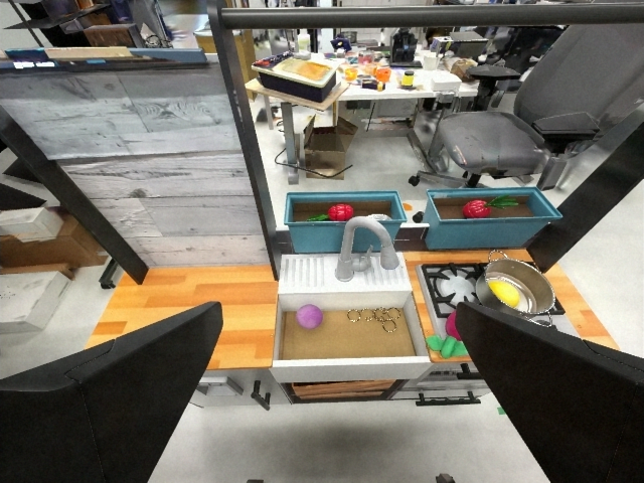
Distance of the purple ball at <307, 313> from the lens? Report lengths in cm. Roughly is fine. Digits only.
65

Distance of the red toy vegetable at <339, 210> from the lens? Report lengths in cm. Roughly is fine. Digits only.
59

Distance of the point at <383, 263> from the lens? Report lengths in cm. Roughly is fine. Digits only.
52

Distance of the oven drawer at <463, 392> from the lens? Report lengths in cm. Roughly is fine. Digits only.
87

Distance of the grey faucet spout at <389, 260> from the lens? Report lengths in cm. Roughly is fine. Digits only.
51

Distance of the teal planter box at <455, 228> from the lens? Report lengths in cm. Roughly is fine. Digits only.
59

